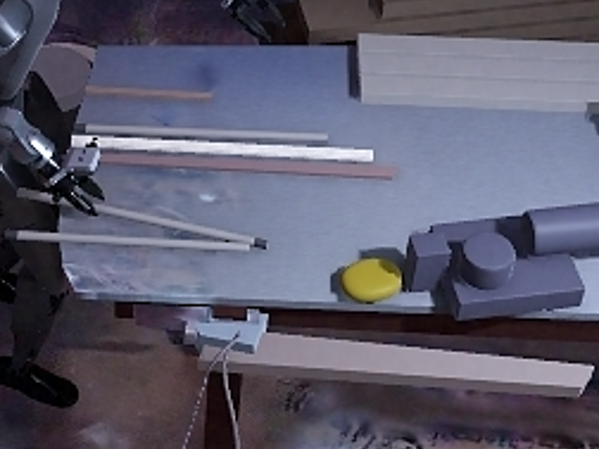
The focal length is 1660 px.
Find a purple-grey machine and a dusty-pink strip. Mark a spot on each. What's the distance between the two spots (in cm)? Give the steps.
Purple-grey machine: at (488, 286), depth ≈ 277.6 cm
Dusty-pink strip: at (379, 174), depth ≈ 304.4 cm
Offset in the image plane ≈ 22.2 cm
Depth offset = 304.4 − 277.6 = 26.8 cm
Distance = √(offset in the image plane² + depth offset²) = √(22.2² + 26.8²) = 34.8 cm
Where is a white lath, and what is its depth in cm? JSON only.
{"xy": [262, 150], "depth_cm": 309.0}
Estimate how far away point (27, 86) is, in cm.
338.5
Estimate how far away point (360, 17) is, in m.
3.93
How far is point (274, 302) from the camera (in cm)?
285.8
